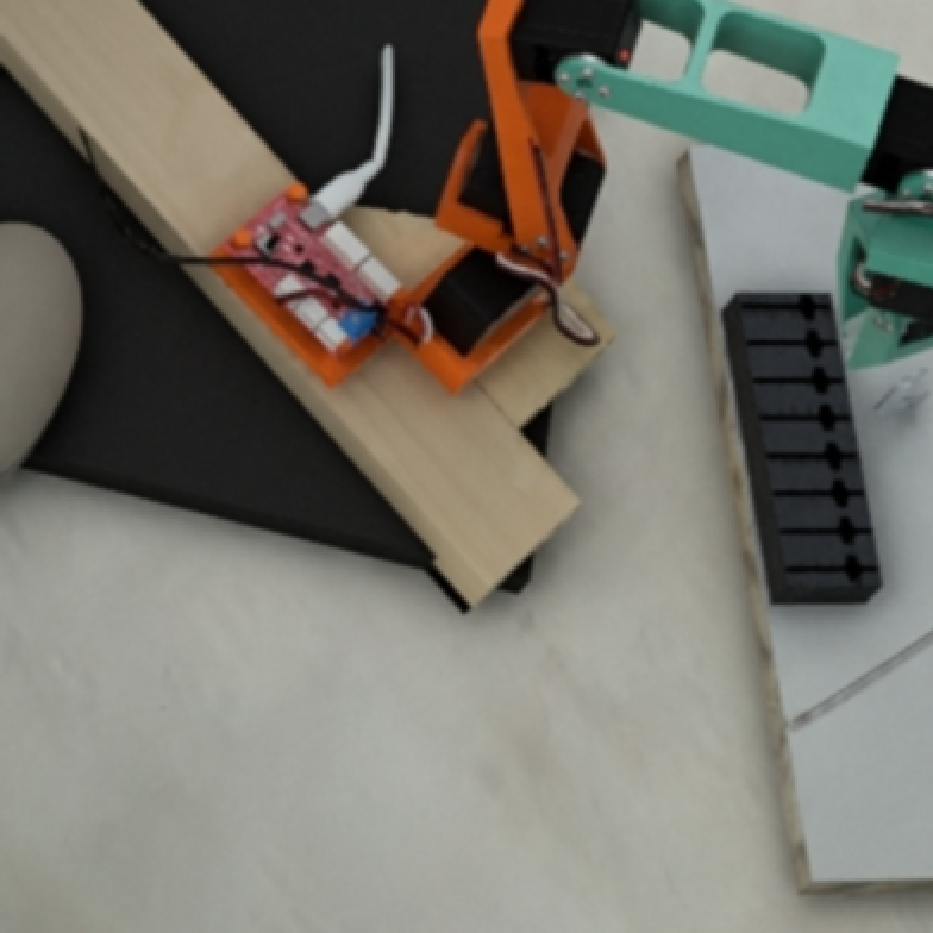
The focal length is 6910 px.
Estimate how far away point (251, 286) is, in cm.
243.5
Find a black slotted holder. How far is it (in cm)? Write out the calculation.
Location: (791, 401)
Endpoints: (774, 292), (828, 604)
Apparent span = √((828 - 774)² + (604 - 292)²) = 317 px
Physical span ≈ 11.9 cm
Depth = focal length · physical span / apparent span = 6910 · 11.9 / 317 = 259.4 cm
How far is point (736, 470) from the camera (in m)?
2.51
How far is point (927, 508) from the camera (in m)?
2.53
